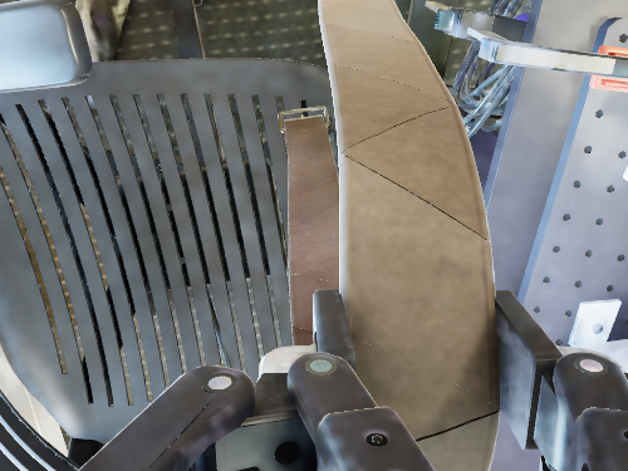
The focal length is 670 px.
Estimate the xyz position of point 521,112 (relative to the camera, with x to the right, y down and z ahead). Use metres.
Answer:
(0.147, -0.087, 0.482)

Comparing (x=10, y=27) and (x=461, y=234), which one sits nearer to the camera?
(x=461, y=234)

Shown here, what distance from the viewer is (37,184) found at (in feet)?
2.55

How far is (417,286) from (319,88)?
584 millimetres

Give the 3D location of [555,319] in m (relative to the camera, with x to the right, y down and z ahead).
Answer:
(0.188, 0.065, 0.529)

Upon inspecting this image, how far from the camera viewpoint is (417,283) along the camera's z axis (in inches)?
6.37

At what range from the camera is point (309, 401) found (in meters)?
0.11

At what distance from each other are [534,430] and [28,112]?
0.71 m

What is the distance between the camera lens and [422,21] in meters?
1.03

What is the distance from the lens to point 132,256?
2.706 ft

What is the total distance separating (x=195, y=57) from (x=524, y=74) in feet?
2.12

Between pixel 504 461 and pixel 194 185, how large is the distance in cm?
44.3

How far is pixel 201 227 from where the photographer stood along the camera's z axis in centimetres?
80.8

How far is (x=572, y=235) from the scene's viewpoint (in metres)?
0.51

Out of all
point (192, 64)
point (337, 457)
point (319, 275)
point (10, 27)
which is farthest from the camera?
point (192, 64)

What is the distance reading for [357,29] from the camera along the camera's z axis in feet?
0.86

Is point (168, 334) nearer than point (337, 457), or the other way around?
point (337, 457)

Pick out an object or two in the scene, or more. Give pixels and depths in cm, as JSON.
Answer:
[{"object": "black chair", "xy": [180, 245], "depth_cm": 84.9}]
